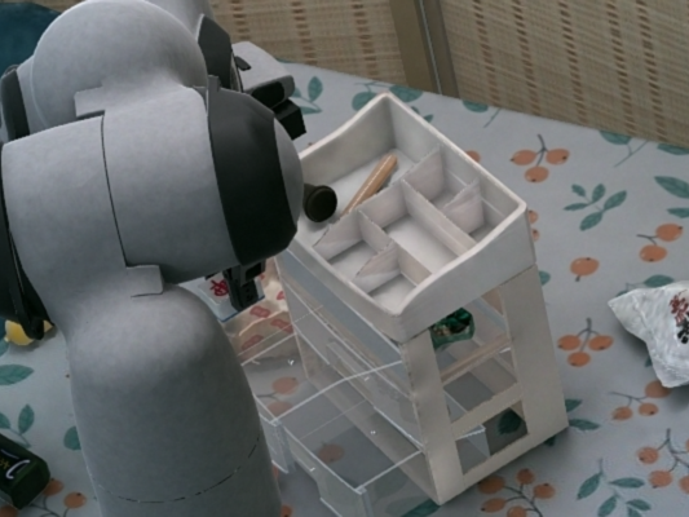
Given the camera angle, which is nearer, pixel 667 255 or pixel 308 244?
pixel 308 244

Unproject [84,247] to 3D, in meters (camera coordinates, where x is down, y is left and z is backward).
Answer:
(-0.007, 0.154, -1.890)

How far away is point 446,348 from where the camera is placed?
2665 mm

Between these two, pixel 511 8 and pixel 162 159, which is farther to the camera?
pixel 511 8

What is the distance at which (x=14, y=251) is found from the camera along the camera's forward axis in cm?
189.3

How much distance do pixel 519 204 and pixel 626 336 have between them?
0.875 feet

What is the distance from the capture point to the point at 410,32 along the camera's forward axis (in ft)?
10.67

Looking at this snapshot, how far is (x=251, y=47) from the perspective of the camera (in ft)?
8.13

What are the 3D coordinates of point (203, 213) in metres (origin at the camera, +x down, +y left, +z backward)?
(-0.026, 0.083, -1.888)

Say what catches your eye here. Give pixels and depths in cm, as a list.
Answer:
- dark green bottle (17,487): 269.5 cm
- black tapered cylinder (323,198): 260.8 cm

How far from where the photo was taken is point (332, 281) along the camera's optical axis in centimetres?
254.9

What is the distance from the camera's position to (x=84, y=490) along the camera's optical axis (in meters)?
2.72

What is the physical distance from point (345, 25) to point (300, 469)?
28.12 inches

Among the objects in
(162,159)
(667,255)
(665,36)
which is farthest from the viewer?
(665,36)

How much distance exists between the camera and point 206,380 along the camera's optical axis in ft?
6.17

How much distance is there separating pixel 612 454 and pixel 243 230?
0.81 metres

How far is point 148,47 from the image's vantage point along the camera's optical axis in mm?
1962

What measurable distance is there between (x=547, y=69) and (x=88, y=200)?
53.02 inches
